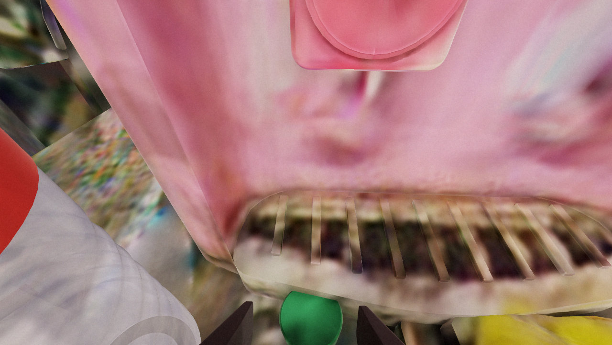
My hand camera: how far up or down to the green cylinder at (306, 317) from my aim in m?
0.013m down

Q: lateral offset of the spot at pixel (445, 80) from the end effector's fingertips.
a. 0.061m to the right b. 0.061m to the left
a

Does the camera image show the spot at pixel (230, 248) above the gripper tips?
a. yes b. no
a

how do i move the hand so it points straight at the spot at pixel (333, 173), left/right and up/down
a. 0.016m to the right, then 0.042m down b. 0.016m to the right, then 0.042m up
b

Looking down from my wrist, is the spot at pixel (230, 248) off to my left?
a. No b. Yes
b

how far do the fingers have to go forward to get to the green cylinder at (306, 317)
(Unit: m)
0.013m

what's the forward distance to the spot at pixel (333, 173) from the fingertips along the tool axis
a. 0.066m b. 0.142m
a

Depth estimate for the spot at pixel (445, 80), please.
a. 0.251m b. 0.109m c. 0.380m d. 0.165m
b

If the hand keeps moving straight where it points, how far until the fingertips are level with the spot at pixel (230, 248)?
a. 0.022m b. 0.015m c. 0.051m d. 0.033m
d

